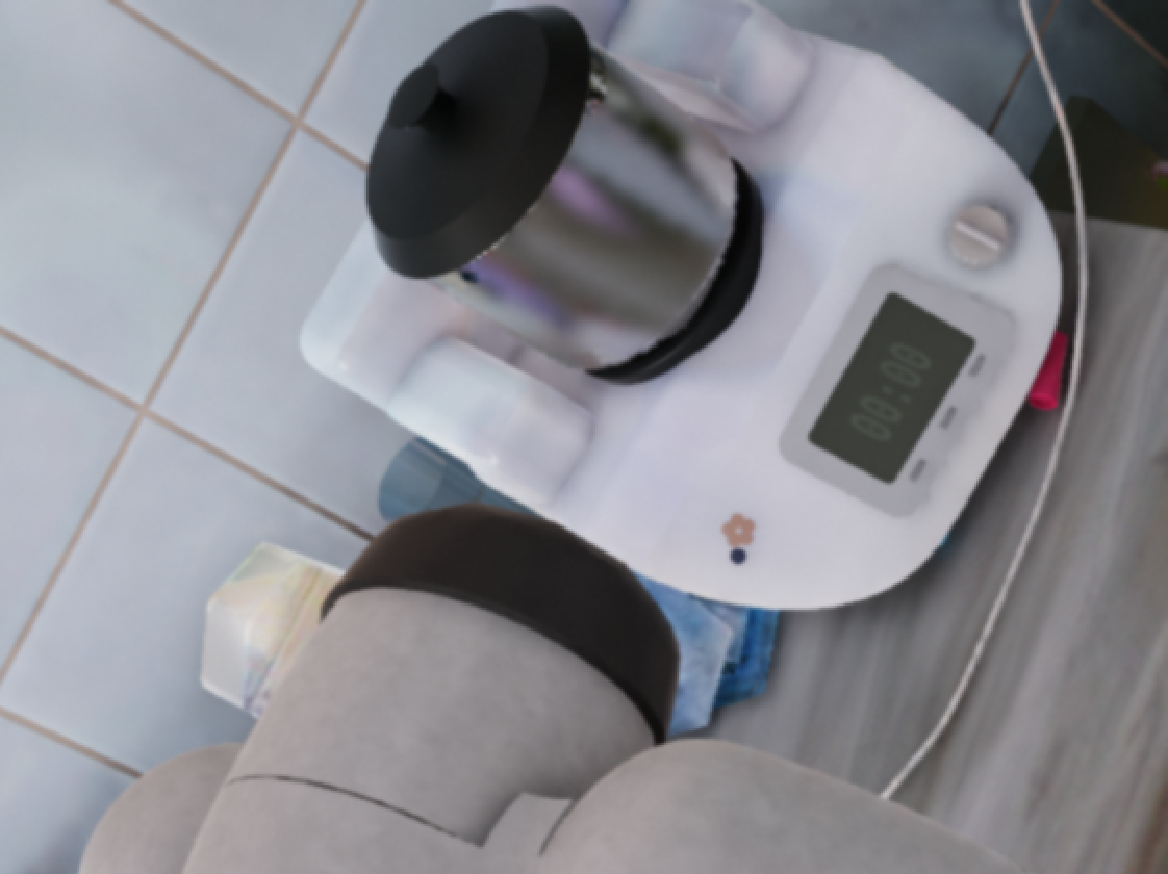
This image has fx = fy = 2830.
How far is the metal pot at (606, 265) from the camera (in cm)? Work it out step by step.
Actual size ≈ 15.4 cm
Opposite edges: (527, 345), (686, 112)
Size in pixels = √((686 − 527)² + (345 − 112)²) = 282 px
Distance = focal length × actual size / size in pixels = 2830 × 15.4 / 282 = 154.5 cm
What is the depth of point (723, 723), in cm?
163.2
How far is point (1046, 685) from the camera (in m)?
1.464
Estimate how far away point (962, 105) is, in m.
2.051
